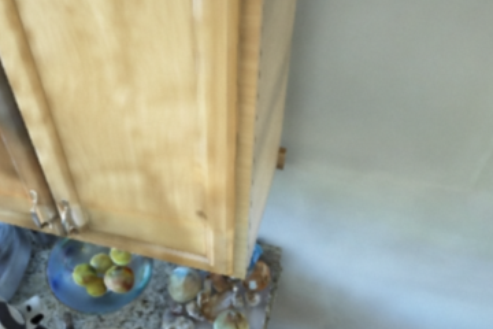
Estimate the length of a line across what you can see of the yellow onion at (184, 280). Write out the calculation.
True size ~ 9.0 cm
Endpoints: (184, 267), (184, 301)
Size in pixels = 301 - 267 = 34 px
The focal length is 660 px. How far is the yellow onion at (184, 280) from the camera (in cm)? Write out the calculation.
Depth = focal length * true size / size in pixels = 660 * 9.0 / 34 = 174.7 cm
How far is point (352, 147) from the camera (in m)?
1.395
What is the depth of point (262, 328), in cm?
175.9
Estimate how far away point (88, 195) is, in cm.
120.7
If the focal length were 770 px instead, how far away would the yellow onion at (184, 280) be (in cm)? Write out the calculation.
Depth = focal length * true size / size in pixels = 770 * 9.0 / 34 = 203.8 cm
